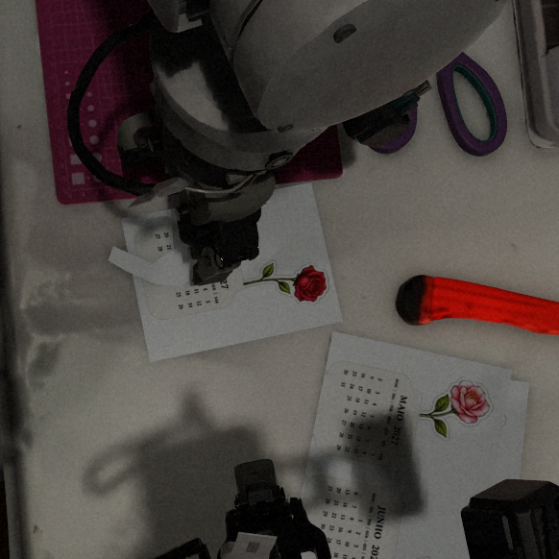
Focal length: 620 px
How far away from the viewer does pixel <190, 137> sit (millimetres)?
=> ~253 millimetres
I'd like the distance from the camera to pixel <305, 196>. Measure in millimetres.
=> ~497 millimetres
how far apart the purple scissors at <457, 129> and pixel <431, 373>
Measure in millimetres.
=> ~194 millimetres
